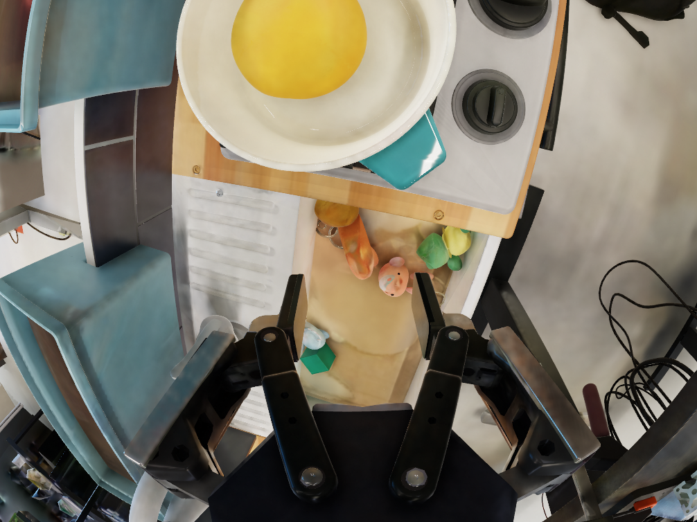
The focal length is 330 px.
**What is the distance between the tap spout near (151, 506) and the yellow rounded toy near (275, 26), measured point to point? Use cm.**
It comes to 27.2 centimetres.

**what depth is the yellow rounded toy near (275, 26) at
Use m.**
0.104 metres.

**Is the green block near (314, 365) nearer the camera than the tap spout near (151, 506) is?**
No

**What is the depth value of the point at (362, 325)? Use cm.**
It's roughly 40.1 centimetres from the lens.

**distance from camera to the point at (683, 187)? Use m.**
Roughly 0.635 metres.

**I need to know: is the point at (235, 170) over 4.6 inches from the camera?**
Yes

